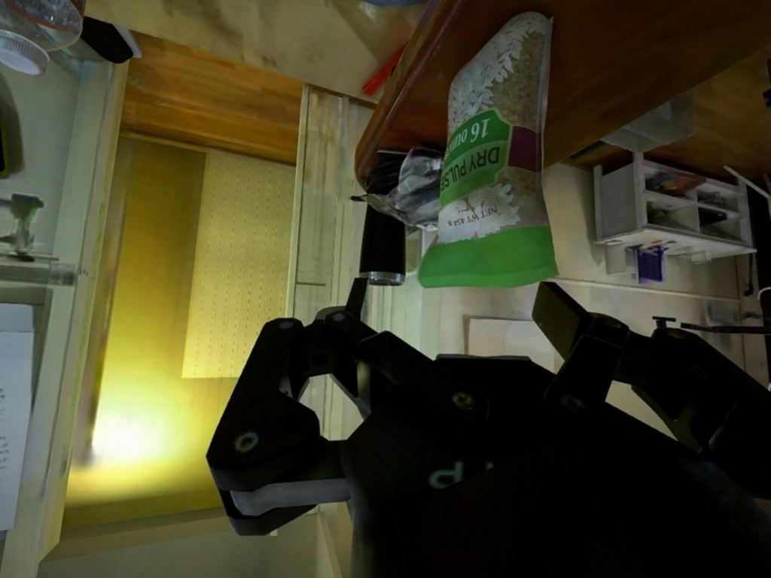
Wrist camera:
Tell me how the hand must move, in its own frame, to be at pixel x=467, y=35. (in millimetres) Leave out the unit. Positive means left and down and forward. [-31, -152, 184]
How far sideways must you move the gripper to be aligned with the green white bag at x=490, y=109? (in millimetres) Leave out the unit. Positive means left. -41
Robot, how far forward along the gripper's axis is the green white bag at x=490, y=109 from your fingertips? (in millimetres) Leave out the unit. 114
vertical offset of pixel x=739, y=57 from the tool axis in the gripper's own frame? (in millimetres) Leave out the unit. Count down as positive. -137
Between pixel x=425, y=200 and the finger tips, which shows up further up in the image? pixel x=425, y=200
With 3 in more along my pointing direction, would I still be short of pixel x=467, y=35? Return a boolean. true
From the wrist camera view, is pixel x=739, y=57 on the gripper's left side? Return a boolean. false
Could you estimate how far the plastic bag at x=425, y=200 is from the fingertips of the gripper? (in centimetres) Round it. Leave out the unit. 30
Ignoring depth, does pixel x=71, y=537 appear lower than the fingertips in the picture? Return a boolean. true
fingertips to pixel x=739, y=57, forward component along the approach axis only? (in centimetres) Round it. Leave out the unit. 19
